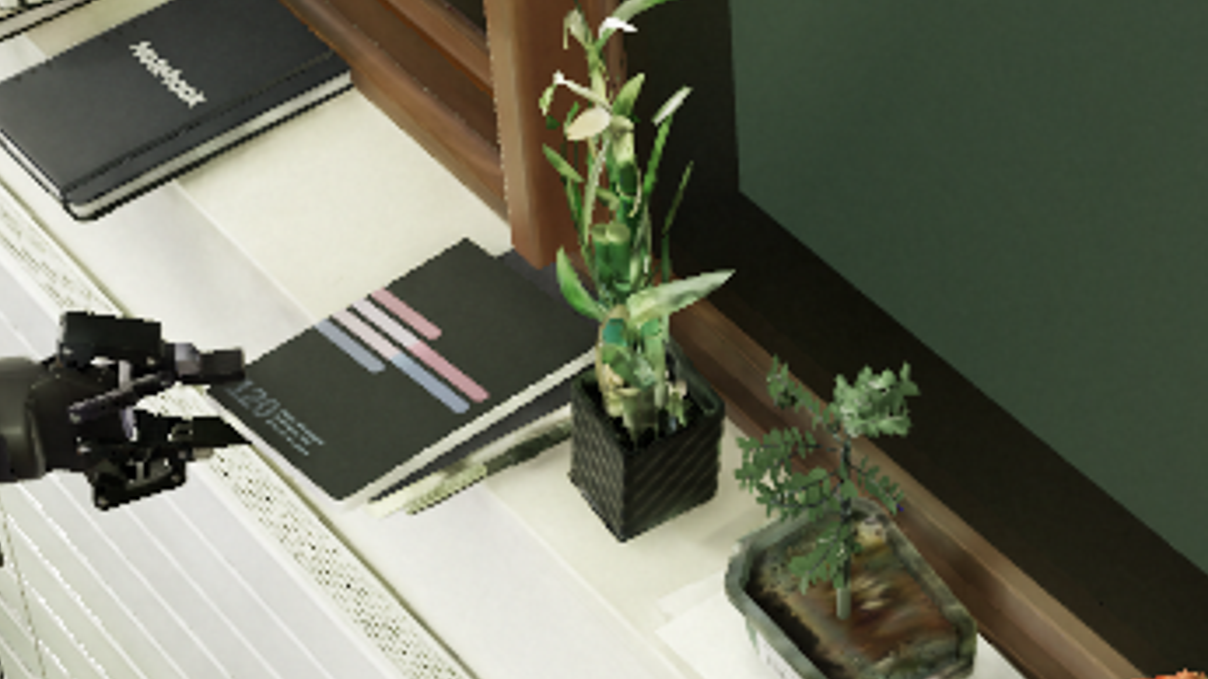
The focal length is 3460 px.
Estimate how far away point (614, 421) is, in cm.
188.2
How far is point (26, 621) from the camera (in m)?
2.826
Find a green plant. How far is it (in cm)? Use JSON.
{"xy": [814, 631], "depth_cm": 175.9}
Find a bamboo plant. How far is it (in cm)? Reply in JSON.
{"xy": [635, 484], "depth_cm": 186.3}
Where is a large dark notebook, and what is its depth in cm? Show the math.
Position in the image: (155, 113)
Opposite edges: (21, 164), (300, 24)
Apparent size = sqrt((300 - 21)^2 + (164 - 24)^2) = 312 px
Physical size: about 20.9 cm
Depth = focal length * physical size / apparent size = 3460 * 20.9 / 312 = 231.8 cm
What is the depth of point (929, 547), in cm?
184.1
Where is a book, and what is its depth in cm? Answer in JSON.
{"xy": [425, 386], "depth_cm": 196.9}
